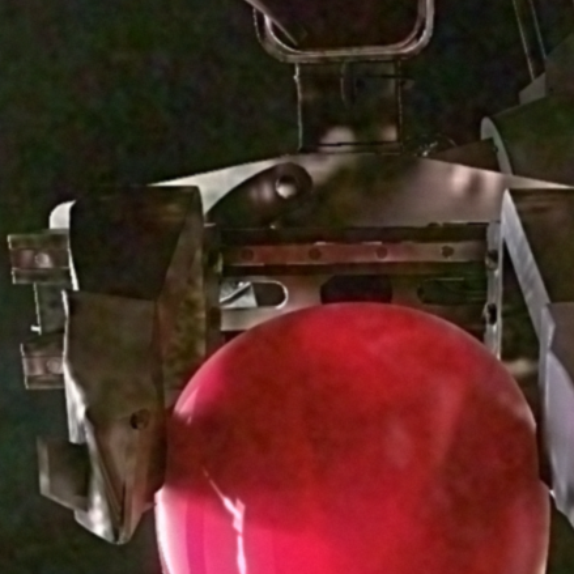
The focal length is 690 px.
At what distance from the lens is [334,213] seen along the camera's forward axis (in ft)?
0.574

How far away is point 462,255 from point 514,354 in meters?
0.028

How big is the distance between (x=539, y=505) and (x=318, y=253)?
8.2cm

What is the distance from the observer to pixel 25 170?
770 millimetres

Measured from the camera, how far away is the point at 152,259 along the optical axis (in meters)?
0.105

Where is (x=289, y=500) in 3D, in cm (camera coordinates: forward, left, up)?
(7.8, -0.1, -2.5)

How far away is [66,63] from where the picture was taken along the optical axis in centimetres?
74.6

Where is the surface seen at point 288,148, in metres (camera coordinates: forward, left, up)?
(0.782, -0.007, 0.153)

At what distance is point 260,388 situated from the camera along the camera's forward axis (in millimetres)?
87

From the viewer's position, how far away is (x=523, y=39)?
67.9 centimetres

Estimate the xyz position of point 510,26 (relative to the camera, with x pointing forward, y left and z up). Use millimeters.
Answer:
(702, -236, 270)

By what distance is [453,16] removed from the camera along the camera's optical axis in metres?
0.703

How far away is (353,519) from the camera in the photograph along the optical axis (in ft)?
0.249

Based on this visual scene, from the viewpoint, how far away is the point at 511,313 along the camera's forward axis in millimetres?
134
